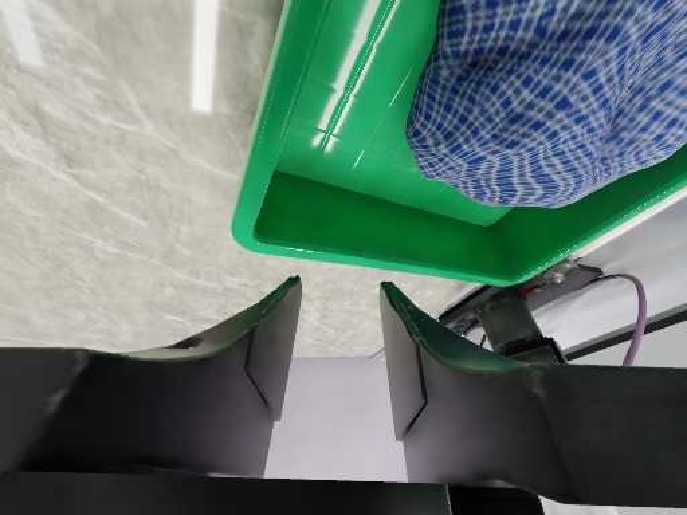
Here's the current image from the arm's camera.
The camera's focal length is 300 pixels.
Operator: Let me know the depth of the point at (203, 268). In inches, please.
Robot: 11.4 in.
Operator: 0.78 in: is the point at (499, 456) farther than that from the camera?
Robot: Yes
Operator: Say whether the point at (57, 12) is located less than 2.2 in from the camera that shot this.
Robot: No
